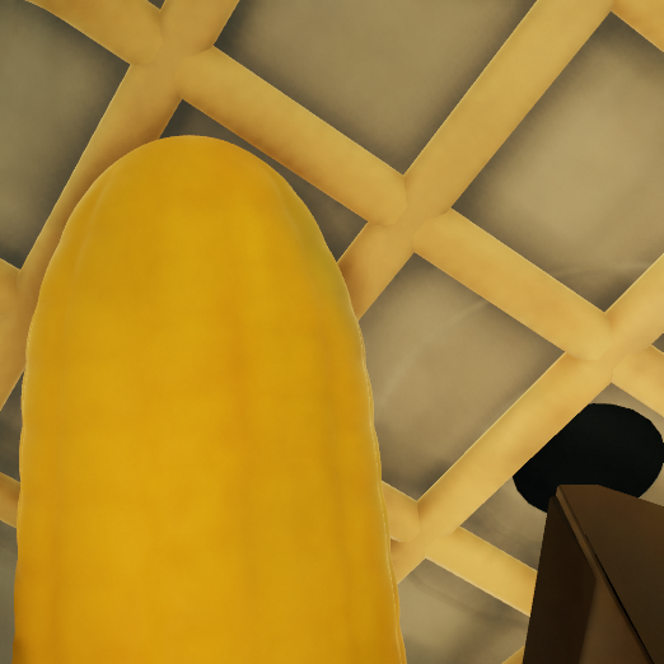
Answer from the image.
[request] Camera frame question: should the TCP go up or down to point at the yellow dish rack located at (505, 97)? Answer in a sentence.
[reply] In the gripper's camera frame, the direction toward the yellow dish rack located at (505, 97) is up.
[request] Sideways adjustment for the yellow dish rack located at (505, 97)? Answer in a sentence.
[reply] With respect to the gripper tips, the lateral displacement of the yellow dish rack located at (505, 97) is 2 centimetres to the right.
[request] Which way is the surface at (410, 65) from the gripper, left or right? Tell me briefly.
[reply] The surface at (410, 65) is positioned to the gripper's right.
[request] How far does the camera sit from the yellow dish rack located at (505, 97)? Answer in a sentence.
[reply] In camera coordinates, the yellow dish rack located at (505, 97) has a depth of 8 centimetres.
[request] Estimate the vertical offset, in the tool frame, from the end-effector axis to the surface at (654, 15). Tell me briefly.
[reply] It's 5 centimetres up.
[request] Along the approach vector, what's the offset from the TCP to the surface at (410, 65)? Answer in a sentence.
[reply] Along the tool axis, the surface at (410, 65) sits beyond the tool tip by 2 centimetres.
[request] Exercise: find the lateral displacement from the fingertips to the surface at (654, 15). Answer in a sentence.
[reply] Taken left-right from the claw, the surface at (654, 15) is located 3 centimetres to the right.
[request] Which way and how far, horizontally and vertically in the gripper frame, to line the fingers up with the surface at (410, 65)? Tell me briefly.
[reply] Move 1 centimetre to the right and 4 centimetres up.
